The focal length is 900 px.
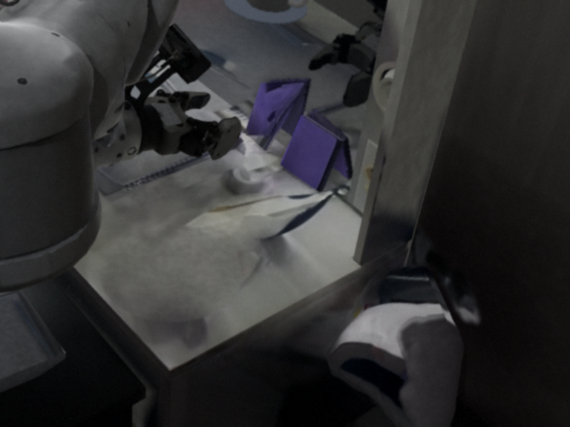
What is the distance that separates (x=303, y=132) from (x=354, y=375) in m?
0.328

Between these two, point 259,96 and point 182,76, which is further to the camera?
point 259,96

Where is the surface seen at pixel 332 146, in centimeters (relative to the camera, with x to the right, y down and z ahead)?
(6.3, -8.8, 118.0)

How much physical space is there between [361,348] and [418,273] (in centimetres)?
11.7

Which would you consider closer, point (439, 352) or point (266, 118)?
point (439, 352)

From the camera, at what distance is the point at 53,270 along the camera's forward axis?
488mm

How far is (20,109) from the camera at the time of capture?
1.423ft

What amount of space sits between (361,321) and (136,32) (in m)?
0.564

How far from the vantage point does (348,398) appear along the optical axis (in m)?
1.168

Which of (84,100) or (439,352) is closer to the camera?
(84,100)

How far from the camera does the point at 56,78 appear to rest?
45.1 cm

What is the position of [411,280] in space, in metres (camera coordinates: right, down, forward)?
(0.155, 0.082, 1.102)

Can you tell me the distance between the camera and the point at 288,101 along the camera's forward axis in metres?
1.217

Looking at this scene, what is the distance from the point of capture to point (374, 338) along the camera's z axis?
108.8 cm

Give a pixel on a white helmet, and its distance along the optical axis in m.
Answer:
(390, 316), 1.079 m

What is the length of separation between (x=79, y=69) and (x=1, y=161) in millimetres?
64

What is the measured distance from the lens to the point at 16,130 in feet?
1.430

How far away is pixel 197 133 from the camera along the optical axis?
113.4 cm
